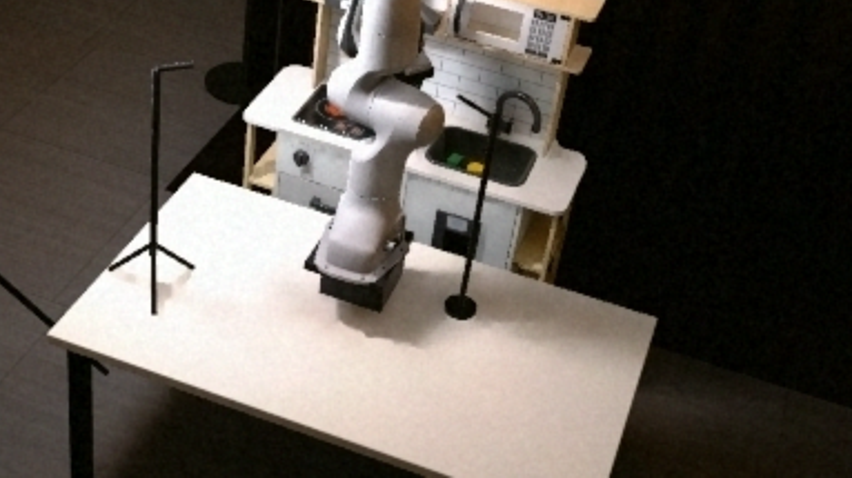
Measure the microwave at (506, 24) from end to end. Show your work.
True size ≈ 26.9 cm
Edges: (449, 9), (564, 40)
Apparent size = √((564 - 449)² + (40 - 9)²) = 119 px
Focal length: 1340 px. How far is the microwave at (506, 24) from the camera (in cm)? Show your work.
Depth = focal length · true size / apparent size = 1340 · 26.9 / 119 = 302.9 cm
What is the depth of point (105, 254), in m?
3.567
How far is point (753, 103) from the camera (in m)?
3.801
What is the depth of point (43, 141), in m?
3.964
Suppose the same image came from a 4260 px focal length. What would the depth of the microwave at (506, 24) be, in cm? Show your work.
Depth = focal length · true size / apparent size = 4260 · 26.9 / 119 = 963.0 cm
